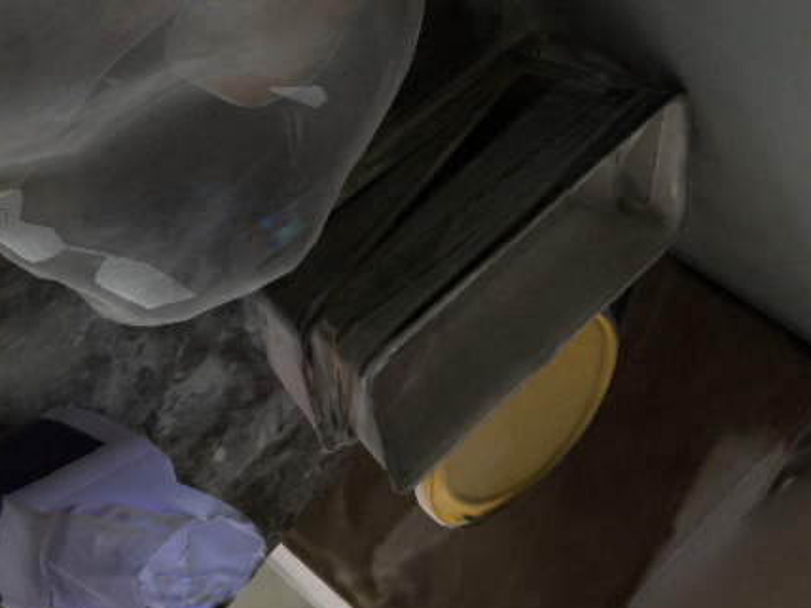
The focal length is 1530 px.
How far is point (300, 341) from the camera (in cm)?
91.3
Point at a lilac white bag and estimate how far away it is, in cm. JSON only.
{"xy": [40, 548], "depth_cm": 88.0}
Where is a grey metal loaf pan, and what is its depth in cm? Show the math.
Location: (467, 313)
Endpoints: (348, 423), (689, 107)
Span in pixels = √((689 − 348)² + (423 − 107)²) = 465 px
True span ≈ 30.2 cm
Depth = focal length × true span / span in pixels = 1530 × 30.2 / 465 = 99.4 cm
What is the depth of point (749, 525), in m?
1.28
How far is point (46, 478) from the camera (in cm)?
90.2
